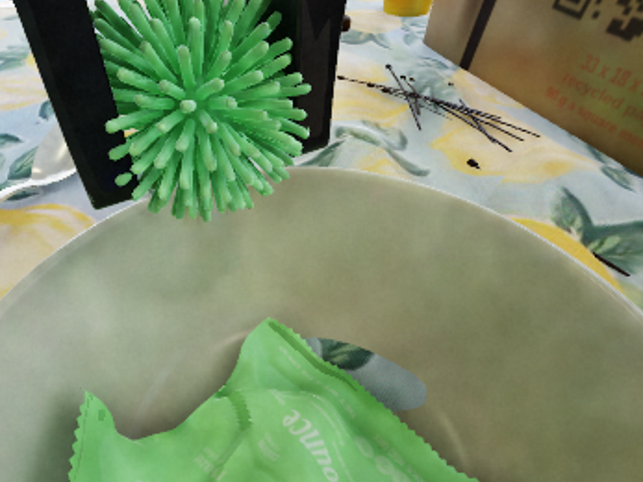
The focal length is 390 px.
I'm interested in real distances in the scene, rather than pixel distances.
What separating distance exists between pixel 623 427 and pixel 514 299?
0.033m

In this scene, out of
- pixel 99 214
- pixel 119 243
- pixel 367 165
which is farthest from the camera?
pixel 367 165

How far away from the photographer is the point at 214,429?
0.105 m

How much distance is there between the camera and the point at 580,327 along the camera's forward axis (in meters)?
0.100

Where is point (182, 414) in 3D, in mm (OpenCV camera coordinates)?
(-44, 54, 118)

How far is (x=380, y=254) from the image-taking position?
13.2 cm

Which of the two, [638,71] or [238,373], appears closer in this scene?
[238,373]

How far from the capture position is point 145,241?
109 millimetres

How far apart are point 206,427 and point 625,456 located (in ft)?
0.312

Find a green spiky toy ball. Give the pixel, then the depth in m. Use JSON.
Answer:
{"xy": [214, 69], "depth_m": 0.048}

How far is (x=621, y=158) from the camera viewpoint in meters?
0.255

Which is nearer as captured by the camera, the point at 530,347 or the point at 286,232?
the point at 530,347

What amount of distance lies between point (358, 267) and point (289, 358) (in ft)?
0.125

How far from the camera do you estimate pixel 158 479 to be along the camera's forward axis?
0.093 metres

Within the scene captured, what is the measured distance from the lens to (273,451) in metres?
0.092

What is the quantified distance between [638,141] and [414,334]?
20.1 centimetres

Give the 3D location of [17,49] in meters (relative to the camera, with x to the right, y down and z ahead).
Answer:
(-0.294, -0.186, 0.339)

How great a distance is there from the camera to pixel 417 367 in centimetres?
13.3
